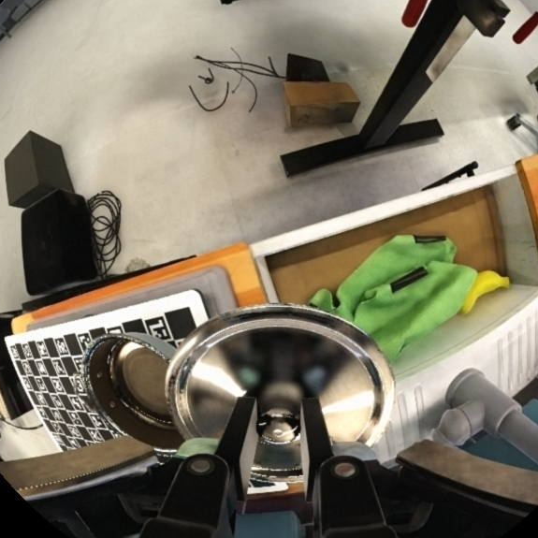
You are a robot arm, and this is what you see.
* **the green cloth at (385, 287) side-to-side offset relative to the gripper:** right by 11 cm
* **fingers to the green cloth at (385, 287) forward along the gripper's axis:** 16 cm
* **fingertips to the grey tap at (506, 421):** 19 cm
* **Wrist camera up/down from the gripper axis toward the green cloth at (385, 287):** up
